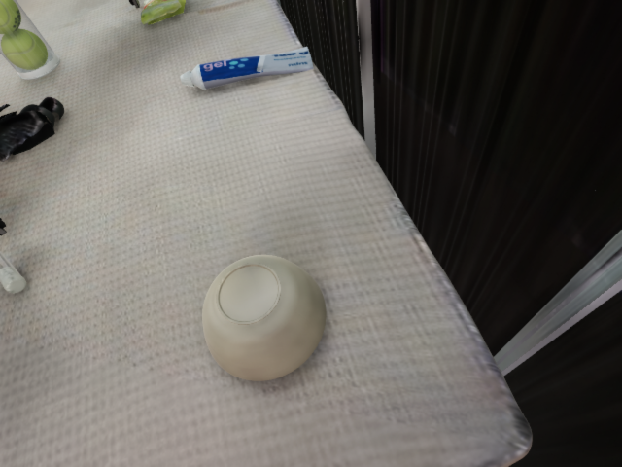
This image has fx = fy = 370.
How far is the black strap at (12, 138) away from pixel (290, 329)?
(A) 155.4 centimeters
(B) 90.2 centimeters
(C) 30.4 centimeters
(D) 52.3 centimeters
(D) 52.3 centimeters
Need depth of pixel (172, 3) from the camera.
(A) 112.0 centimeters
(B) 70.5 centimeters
(B) 70.5 centimeters
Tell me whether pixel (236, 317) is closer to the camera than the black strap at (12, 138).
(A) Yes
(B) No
(A) Yes
